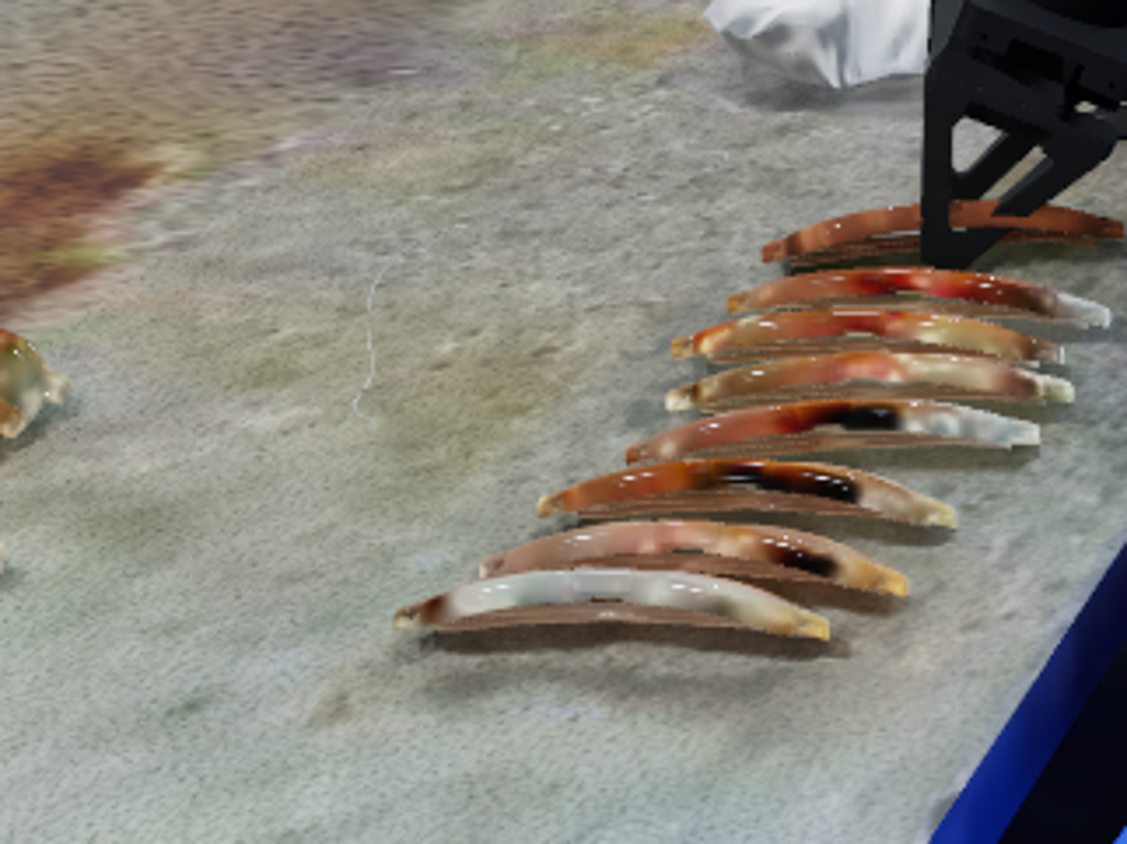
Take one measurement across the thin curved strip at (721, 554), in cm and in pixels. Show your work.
True size ≈ 10.8 cm
Opposite edges: (515, 547), (881, 560)
Apparent size = √((881 − 515)² + (560 − 547)²) = 366 px
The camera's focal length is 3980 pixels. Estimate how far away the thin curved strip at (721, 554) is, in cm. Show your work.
Distance from the camera = focal length × true size / apparent size = 3980 × 10.8 / 366 = 117.4 cm
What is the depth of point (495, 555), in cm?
124.3
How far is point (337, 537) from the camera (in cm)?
127.1
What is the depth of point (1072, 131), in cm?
133.5
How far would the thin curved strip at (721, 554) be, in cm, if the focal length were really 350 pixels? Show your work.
Distance from the camera = focal length × true size / apparent size = 350 × 10.8 / 366 = 10.3 cm
